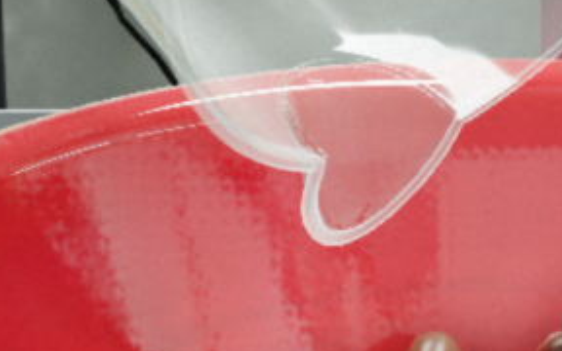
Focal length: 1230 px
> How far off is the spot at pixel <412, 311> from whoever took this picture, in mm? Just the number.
186
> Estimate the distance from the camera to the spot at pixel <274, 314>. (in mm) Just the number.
180
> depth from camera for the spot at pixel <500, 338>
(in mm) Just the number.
186
